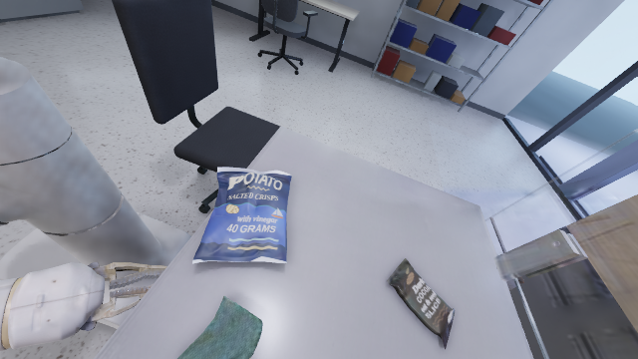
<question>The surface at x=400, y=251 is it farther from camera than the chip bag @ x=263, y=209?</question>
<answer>yes</answer>
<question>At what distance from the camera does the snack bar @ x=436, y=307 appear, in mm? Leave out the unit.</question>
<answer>372</answer>
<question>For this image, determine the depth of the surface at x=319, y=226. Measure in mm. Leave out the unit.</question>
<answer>434</answer>
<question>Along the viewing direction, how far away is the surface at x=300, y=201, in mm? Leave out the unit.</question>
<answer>462</answer>
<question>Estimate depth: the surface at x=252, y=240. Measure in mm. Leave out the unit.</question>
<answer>345</answer>
